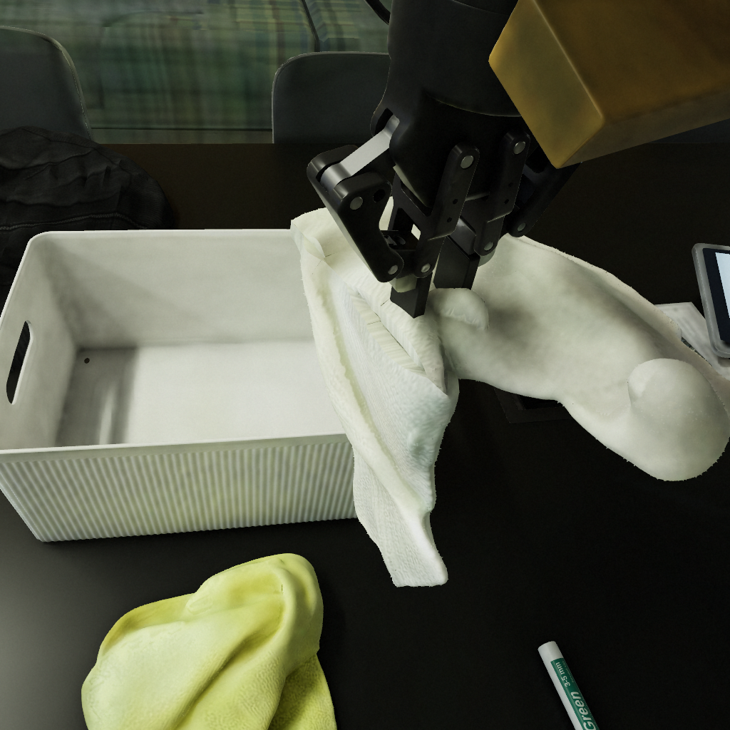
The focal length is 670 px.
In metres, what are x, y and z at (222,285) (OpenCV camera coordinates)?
(-0.167, -0.093, 0.779)

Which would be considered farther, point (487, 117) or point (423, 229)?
point (423, 229)

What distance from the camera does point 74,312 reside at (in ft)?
2.53

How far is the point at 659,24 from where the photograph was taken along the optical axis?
152 mm

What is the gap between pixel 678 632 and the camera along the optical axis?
0.63 m

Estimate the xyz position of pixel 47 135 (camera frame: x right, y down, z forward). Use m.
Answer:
(-0.505, -0.365, 1.062)

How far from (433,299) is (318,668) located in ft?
1.26

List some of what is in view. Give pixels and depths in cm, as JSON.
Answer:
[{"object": "white towel", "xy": [392, 375], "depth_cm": 32.7}, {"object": "green marker", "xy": [567, 688], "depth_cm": 57.0}]

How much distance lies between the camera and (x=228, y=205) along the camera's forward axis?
106.6 cm

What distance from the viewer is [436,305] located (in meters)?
0.33

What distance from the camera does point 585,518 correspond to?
2.341ft

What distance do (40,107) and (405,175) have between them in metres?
1.34

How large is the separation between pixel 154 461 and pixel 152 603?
0.14 metres

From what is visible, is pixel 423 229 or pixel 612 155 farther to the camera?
pixel 612 155

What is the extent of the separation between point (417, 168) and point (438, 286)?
10.3 centimetres

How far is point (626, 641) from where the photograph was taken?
2.042 feet

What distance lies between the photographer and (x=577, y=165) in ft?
0.99

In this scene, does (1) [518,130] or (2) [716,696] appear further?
(2) [716,696]
